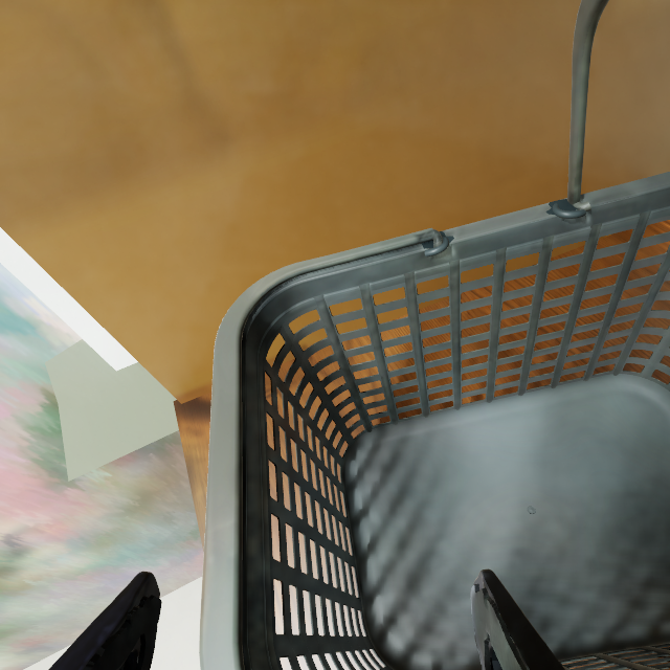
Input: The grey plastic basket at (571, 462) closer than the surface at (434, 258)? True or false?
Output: false
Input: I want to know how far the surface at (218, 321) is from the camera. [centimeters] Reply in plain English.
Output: From the viewpoint of this photo, the surface at (218, 321) is 53.4 centimeters away.
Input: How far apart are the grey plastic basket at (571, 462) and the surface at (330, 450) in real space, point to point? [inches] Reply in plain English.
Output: In the real scene, the grey plastic basket at (571, 462) and the surface at (330, 450) are separated by 9.7 inches, point to point.
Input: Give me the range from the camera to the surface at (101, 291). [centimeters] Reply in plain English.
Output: In camera coordinates, the surface at (101, 291) has a depth of 45.1 centimeters.
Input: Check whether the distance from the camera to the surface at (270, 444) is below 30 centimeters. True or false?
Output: false
